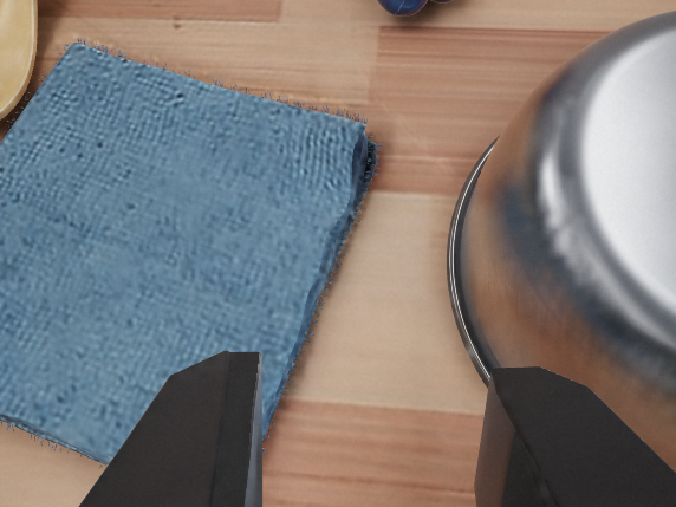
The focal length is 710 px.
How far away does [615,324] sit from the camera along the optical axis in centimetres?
13.0

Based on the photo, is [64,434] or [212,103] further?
[212,103]

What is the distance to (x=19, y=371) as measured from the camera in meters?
0.172

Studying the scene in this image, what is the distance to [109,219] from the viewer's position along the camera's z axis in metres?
0.190

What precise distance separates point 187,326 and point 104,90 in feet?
0.259

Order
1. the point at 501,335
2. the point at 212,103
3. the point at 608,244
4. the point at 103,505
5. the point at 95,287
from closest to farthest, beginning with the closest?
the point at 103,505, the point at 608,244, the point at 501,335, the point at 95,287, the point at 212,103

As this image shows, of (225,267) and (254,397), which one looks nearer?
(254,397)

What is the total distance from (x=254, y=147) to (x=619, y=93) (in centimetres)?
9.6

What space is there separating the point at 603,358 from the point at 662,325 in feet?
0.041

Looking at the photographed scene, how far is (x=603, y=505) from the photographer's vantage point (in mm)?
67

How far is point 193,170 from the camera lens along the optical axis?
195 mm

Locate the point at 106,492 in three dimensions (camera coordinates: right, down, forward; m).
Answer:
(-0.022, 0.022, 0.066)

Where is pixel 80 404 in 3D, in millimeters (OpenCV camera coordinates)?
(-61, 36, 169)

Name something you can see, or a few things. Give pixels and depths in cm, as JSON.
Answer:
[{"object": "yellow brush", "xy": [5, 21], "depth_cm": 22.6}, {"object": "blue cloth", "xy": [47, 246], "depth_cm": 18.7}]

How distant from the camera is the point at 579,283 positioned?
5.25 inches

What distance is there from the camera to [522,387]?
8.6cm

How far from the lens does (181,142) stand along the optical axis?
7.83 inches

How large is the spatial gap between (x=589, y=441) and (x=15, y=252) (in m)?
0.160
